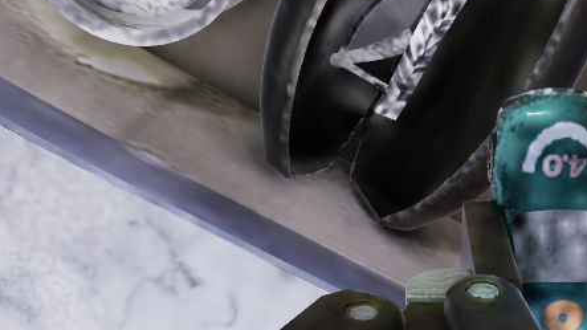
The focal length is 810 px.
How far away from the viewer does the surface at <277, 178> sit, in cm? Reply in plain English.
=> Its depth is about 31.8 cm.
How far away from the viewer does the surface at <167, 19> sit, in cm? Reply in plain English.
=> Its depth is about 33.2 cm.
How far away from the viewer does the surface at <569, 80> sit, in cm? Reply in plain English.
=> Its depth is about 27.5 cm.
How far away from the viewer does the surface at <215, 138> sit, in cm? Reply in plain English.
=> Its depth is about 32.3 cm.
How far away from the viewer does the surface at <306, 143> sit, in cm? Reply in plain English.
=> Its depth is about 34.8 cm.
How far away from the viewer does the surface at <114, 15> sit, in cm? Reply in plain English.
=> Its depth is about 31.9 cm.
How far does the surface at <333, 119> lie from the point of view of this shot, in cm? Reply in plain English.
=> I'd estimate 34.8 cm.
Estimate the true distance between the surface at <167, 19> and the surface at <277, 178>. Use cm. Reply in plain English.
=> About 7.9 cm apart.
